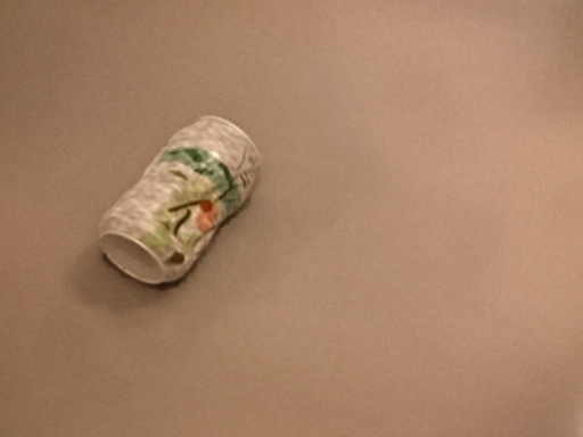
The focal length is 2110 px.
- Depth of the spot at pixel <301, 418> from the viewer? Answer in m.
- 1.33 metres
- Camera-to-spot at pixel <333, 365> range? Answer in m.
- 1.36 metres
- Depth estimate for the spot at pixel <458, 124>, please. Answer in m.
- 1.48 metres
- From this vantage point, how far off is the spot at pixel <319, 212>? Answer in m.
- 1.43 metres
